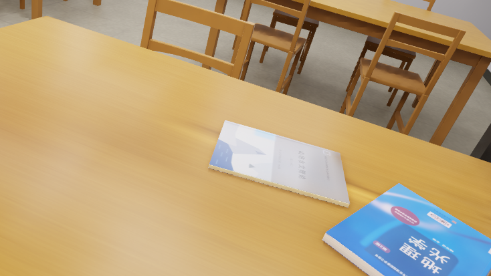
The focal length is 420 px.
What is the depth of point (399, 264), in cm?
63.9
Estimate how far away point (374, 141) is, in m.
1.036
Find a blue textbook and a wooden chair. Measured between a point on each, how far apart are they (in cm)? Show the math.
Blue textbook: at (388, 247), depth ≈ 66.9 cm
Wooden chair: at (236, 27), depth ≈ 139.2 cm
Gap in the image plane ≈ 57.9 cm
Depth gap = 139.2 - 66.9 = 72.3 cm
Distance = √(gap in the image plane² + depth gap²) = √(57.9² + 72.3²) = 92.6 cm
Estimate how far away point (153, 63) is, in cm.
116.2
